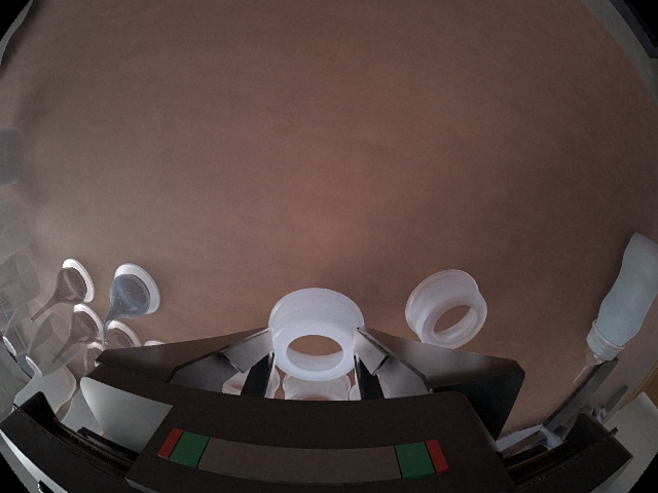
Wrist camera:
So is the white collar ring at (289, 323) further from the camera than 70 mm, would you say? Yes.
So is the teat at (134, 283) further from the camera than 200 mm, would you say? No.
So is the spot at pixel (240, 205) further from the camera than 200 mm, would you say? No.
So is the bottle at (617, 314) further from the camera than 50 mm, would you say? Yes.
